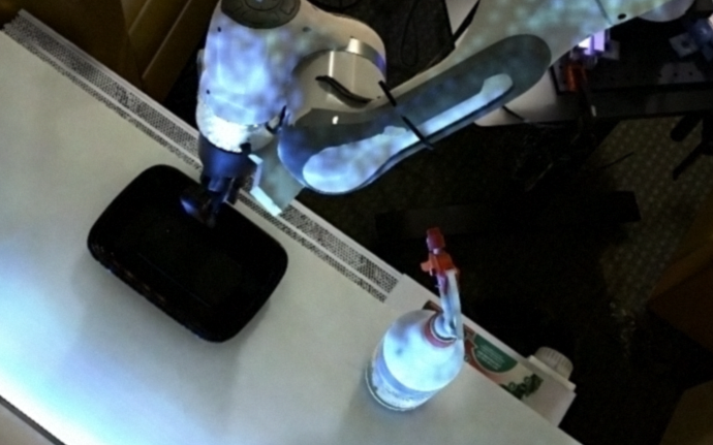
(1) I'm trying to tell which is farther from the camera, the spray bottle @ [407, 383] or the black tray @ [159, 250].
Solution: the black tray
(2) how far is the black tray @ [159, 250] from the spray bottle @ [407, 383] in real life
Measure in mm.
Solution: approximately 369 mm
(3) Q: distance between pixel [253, 162] and pixel [512, 61] in mm?
Solution: approximately 334 mm
(4) How far into the scene is pixel [512, 61], counting from the camera in mm?
Solution: approximately 693 mm
